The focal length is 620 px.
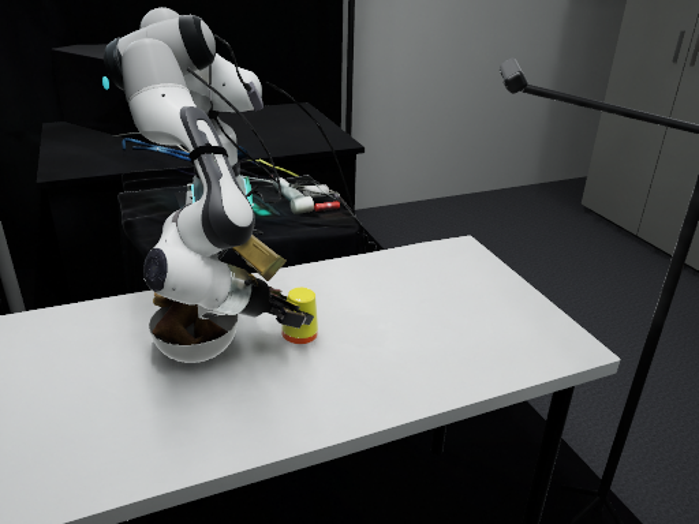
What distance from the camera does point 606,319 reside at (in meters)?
2.699

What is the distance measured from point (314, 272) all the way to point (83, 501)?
756 millimetres

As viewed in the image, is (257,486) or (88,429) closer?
(88,429)

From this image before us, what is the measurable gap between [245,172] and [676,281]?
139.8 centimetres

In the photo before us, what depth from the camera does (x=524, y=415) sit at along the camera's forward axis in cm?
216.0

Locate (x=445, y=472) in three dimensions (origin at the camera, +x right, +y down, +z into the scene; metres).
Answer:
(0.301, 0.660, 1.927)

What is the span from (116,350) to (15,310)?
1.619 meters

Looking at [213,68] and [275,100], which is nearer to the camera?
[213,68]

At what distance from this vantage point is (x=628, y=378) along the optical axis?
7.719 ft

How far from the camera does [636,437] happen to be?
208.4 centimetres

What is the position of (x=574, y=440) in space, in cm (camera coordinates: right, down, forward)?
(75.3, 59.7, 206.6)

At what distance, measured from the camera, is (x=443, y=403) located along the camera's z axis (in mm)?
1118

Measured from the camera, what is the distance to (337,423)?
1067 mm

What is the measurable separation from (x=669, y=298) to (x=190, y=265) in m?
0.914

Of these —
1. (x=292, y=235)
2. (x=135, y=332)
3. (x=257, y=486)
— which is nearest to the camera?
(x=135, y=332)

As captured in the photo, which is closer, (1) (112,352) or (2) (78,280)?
(1) (112,352)

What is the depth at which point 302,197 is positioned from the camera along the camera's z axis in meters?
1.736

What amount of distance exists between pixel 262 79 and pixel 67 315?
1.919 metres

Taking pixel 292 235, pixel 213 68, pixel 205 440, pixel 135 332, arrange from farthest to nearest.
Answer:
pixel 292 235, pixel 213 68, pixel 135 332, pixel 205 440

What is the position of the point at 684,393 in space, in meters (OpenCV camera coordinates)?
(1.242, 0.488, 2.285)

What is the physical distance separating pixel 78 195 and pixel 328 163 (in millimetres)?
940

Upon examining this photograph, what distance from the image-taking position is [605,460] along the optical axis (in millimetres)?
1990

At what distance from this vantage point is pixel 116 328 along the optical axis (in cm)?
129.6
